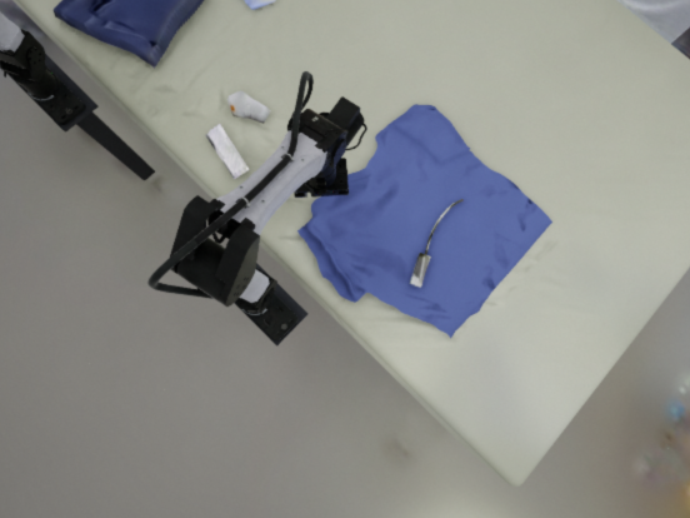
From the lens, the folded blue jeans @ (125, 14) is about 101.1 centimetres away.
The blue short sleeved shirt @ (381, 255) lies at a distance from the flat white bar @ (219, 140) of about 46.1 centimetres.
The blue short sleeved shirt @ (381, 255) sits 96.0 centimetres from the camera.
